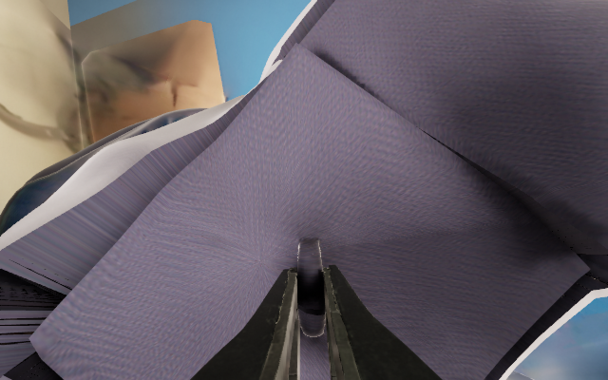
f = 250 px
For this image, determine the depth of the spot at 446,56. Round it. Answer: Roughly 12 centimetres
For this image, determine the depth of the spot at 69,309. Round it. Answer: Roughly 11 centimetres
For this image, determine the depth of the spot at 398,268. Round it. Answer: Roughly 12 centimetres
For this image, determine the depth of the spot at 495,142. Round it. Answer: Roughly 11 centimetres
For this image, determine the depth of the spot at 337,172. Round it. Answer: Roughly 11 centimetres
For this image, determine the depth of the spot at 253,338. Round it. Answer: Roughly 5 centimetres
